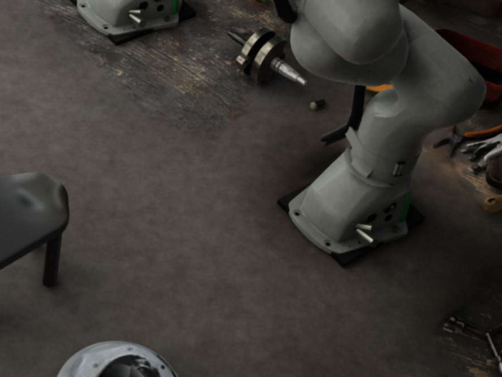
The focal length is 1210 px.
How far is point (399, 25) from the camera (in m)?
1.623
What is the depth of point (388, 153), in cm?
201.4
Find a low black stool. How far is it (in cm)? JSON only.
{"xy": [22, 218], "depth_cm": 182.9}
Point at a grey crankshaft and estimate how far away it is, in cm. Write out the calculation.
Location: (255, 55)
Edges: (264, 27), (269, 77)
Size in the image = √((269 - 264)² + (77 - 27)²) = 50 px
Actual size ≈ 10.3 cm
Depth = focal length · actual size / size in the image = 1210 · 10.3 / 50 = 249.3 cm
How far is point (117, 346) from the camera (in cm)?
178.3
